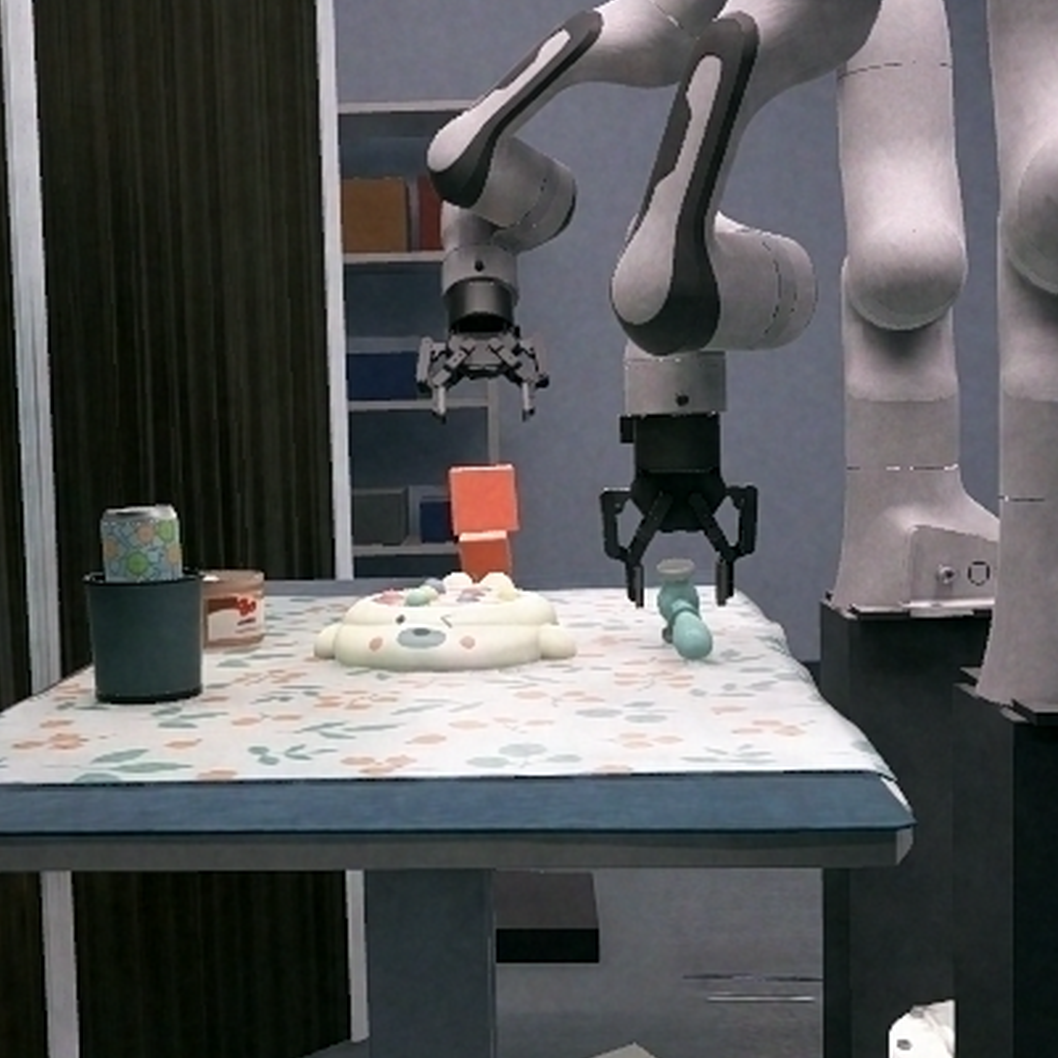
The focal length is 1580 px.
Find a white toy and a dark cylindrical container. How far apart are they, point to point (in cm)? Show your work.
White toy: pixel (407, 631), depth ≈ 130.2 cm
Dark cylindrical container: pixel (133, 637), depth ≈ 117.1 cm
Gap in the image plane ≈ 19.7 cm
Depth gap = 130.2 - 117.1 = 13.1 cm
Total distance = sqrt(gap in the image plane^2 + depth gap^2) = sqrt(19.7^2 + 13.1^2) = 23.7 cm
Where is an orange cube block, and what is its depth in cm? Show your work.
Pixel: (470, 489)
Edges: (451, 501), (514, 498)
Span in the image = sqrt((514 - 451)^2 + (501 - 498)^2) = 63 px
Real span ≈ 6.6 cm
Distance = focal length * real span / span in the image = 1580 * 6.6 / 63 = 165.5 cm
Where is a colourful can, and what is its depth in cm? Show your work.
Pixel: (146, 547)
Edges: (102, 543), (179, 543)
Span in the image = 179 - 102 = 77 px
Real span ≈ 5.6 cm
Distance = focal length * real span / span in the image = 1580 * 5.6 / 77 = 114.9 cm
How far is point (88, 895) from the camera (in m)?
2.027
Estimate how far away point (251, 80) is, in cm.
214.9
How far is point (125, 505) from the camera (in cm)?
204.1
